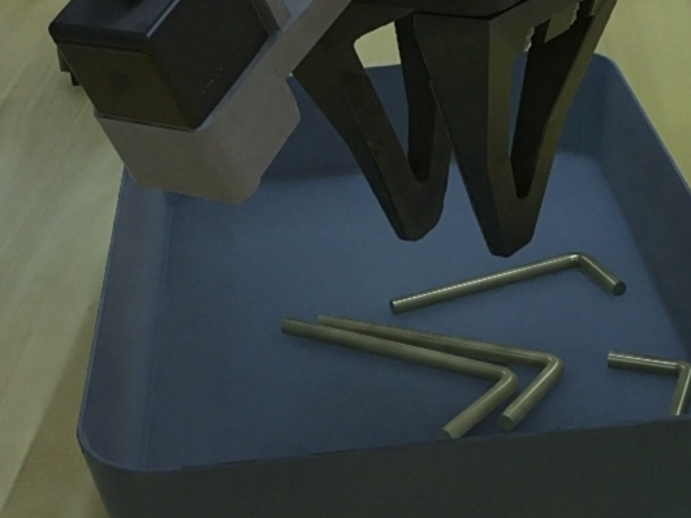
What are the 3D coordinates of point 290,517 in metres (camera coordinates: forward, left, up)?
(0.400, 0.013, -0.063)

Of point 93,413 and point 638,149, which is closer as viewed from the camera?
point 93,413

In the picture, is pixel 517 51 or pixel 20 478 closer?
pixel 517 51

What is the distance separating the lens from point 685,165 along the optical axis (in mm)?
623

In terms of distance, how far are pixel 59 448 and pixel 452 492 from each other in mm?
140

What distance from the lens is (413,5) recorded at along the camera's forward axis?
1.215 ft

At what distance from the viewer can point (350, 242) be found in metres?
0.584

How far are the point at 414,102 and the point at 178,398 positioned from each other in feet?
0.407

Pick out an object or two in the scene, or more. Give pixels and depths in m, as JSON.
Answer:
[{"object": "hex key", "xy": [474, 368], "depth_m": 0.491}]

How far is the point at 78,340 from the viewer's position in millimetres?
543

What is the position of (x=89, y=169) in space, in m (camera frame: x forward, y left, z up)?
(0.673, 0.105, 0.037)

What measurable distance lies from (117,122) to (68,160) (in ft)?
1.159

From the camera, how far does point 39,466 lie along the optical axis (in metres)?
0.477

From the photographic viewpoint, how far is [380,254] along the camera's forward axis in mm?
573

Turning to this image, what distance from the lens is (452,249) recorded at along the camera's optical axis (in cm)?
57.2

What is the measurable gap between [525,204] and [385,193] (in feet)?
0.119

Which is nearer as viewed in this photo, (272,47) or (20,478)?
(272,47)

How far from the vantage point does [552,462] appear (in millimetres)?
395
